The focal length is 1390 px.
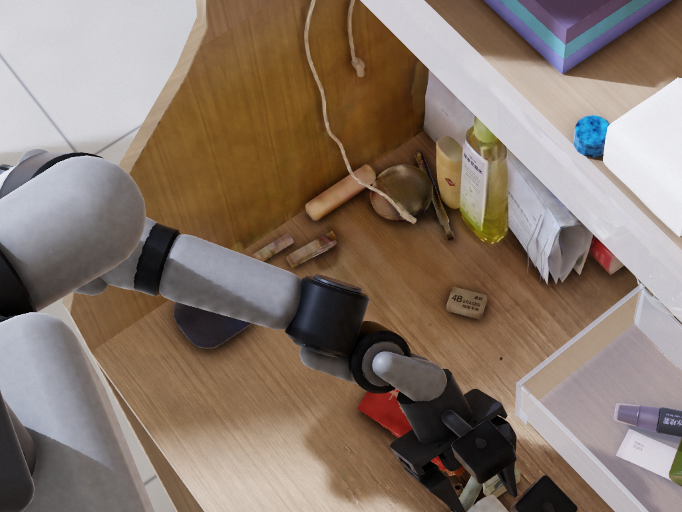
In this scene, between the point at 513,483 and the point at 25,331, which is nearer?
the point at 25,331

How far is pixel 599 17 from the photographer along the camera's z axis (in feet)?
3.782

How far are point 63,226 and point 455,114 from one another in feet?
2.142

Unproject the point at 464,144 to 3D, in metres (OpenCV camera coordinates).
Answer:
(0.126, -0.113, 1.415)

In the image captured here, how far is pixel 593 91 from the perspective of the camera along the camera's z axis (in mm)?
1175

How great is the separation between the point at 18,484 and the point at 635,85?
689 millimetres

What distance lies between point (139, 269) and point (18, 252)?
0.973ft

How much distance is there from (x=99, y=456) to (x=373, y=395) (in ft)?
2.111

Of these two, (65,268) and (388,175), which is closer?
(65,268)

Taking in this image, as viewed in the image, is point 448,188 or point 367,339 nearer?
point 367,339

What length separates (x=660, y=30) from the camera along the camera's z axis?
47.26 inches

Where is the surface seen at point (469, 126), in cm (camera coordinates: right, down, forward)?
(13.7, -13.8, 147.8)

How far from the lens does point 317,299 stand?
3.985ft

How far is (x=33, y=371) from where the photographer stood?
0.853 meters

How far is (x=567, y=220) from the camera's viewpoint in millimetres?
1393

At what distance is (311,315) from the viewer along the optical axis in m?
1.216

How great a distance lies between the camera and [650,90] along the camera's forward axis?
1170 millimetres
